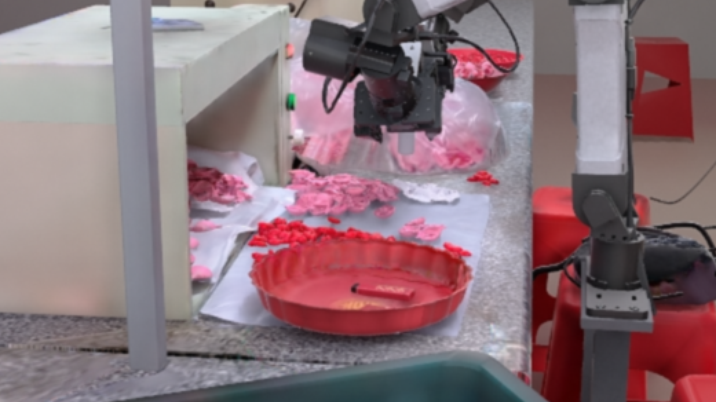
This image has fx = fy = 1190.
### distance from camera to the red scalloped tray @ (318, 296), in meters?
approx. 1.40 m

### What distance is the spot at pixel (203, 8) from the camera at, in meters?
approx. 1.82 m

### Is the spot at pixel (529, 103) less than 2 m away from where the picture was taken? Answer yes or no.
no

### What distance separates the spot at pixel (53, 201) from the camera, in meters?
approx. 1.32 m

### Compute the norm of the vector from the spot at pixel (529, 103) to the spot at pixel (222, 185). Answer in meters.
approx. 1.08 m

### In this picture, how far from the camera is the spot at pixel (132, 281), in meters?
approx. 1.18 m

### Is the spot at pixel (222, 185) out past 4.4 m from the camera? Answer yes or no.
no

